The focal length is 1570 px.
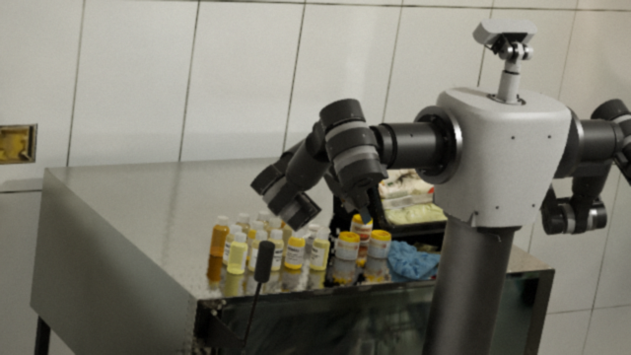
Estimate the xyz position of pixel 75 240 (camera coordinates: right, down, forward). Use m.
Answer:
(-0.644, 0.168, 4.204)

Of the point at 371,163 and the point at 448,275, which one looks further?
the point at 448,275

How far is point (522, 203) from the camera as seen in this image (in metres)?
3.536

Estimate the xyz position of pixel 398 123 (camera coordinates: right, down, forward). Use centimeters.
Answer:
(18.1, -11.7, 341.0)

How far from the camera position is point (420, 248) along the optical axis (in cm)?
416.1

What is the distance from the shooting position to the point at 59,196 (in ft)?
14.054

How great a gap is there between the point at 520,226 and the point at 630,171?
34.6cm

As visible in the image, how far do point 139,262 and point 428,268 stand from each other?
739mm

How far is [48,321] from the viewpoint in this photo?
4377 mm

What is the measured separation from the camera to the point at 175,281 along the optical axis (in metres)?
3.722

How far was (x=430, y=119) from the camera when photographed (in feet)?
11.376

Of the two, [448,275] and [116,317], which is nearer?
[448,275]

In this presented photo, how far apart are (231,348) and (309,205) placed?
0.391 metres

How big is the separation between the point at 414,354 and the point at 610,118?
794mm

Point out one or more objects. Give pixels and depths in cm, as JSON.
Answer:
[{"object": "blue cloth", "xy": [416, 261], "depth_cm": 401.9}, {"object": "jar", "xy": [375, 248], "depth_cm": 406.7}, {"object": "pale yellow bottle", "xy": [318, 245], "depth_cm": 390.7}]

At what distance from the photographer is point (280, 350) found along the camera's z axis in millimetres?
3798

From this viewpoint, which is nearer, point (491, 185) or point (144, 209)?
point (491, 185)

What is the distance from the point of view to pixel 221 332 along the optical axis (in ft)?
11.875
